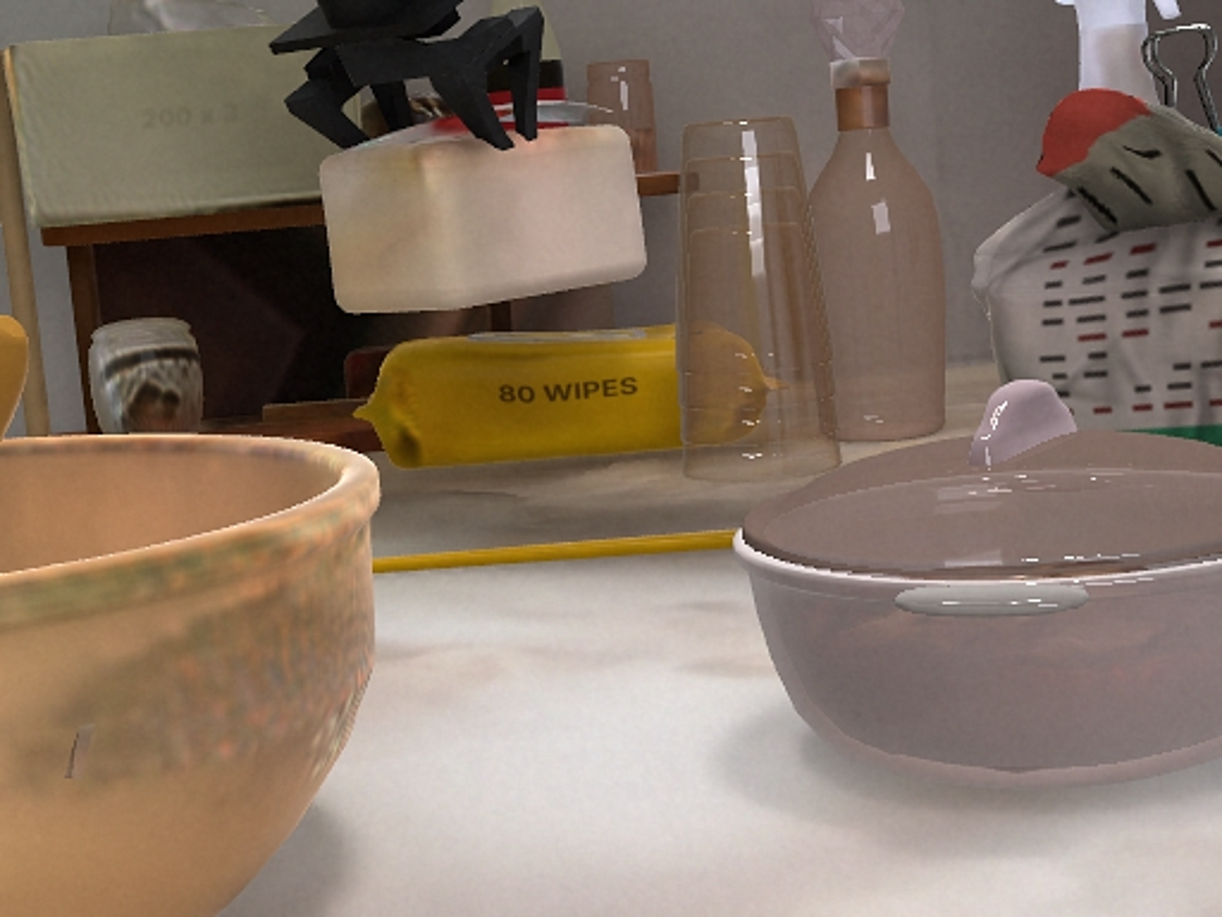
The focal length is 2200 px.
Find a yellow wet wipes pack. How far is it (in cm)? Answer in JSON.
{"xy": [571, 390], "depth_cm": 115.3}
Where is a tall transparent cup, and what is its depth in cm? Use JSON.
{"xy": [743, 213], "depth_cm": 104.6}
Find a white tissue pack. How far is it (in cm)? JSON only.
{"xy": [538, 197], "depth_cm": 104.8}
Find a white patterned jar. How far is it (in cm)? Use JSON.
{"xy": [132, 390], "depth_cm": 128.3}
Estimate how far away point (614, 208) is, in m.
1.086
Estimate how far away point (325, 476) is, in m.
0.568
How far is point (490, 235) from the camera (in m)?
1.022
